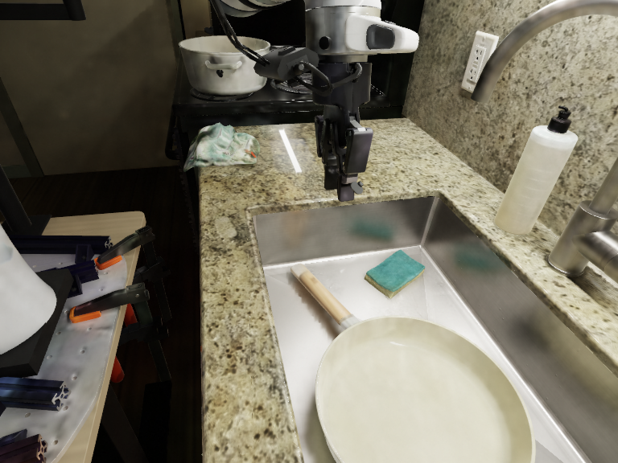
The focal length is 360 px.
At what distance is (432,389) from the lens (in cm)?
56.1

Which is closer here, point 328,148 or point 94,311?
point 328,148

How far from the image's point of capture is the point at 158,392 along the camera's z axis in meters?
1.14

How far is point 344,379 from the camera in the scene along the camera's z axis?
0.57 metres

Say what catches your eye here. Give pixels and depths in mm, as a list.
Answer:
- green sponge [401, 267]: 757 mm
- faucet [553, 13]: 412 mm
- white soap bottle [545, 153]: 541 mm
- cream pan [418, 374]: 581 mm
- dish cloth [212, 149]: 801 mm

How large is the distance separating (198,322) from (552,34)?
144.4 cm

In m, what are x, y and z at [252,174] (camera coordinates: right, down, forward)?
(-0.120, -0.120, 0.766)

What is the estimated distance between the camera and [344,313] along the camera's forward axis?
0.62 meters

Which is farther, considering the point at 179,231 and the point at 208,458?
the point at 179,231

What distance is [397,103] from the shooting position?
106.9 cm

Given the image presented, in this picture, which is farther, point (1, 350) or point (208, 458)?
point (1, 350)

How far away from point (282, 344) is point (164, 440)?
687 mm

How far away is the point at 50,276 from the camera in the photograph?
1.810 feet

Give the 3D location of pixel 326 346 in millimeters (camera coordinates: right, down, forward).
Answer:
(30, 196, 620)

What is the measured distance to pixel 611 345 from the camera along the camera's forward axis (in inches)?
17.81

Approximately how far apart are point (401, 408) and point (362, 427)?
0.07 metres

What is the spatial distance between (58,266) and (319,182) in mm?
501

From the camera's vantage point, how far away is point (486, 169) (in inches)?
30.85
